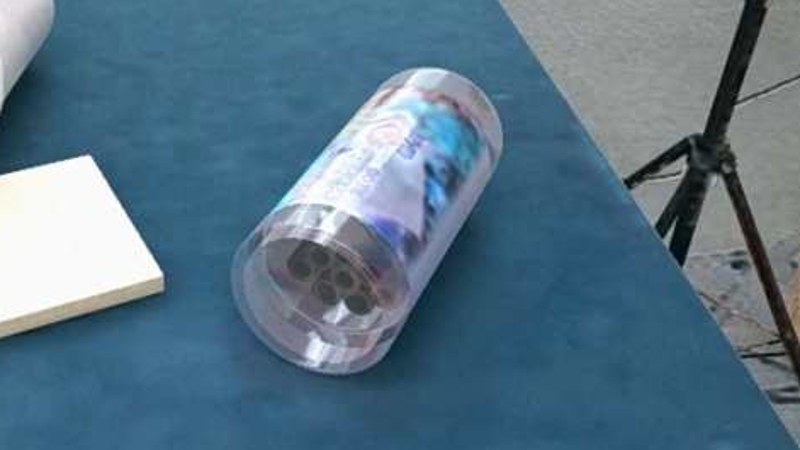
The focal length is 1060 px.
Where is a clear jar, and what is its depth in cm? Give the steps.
Pixel: (420, 151)
Edges: (344, 127), (466, 215)
Size in pixels = √((466 − 344)² + (215 − 127)²) = 150 px
Physical size ≈ 4.9 cm
Distance = focal length × physical size / size in pixels = 1060 × 4.9 / 150 = 34.6 cm
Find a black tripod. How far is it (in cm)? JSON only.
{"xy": [715, 145], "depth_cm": 111.6}
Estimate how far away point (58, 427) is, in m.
0.299
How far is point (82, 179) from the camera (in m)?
0.383
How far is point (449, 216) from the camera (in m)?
0.328
